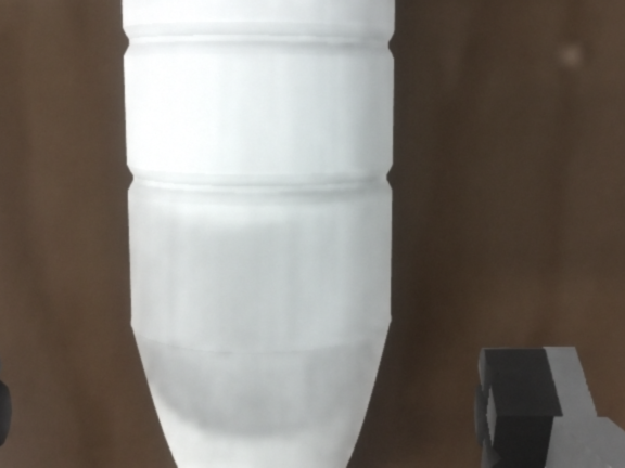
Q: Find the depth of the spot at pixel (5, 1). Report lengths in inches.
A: 8.0 inches.
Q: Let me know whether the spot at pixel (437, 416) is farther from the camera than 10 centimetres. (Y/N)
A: Y.
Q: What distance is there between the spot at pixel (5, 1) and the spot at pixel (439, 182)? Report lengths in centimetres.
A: 10.2 centimetres.
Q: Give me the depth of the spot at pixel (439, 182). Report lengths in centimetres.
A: 20.5 centimetres.
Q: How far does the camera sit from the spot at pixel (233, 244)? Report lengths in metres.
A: 0.158 metres.
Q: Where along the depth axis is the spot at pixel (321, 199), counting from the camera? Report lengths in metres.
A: 0.160 metres.
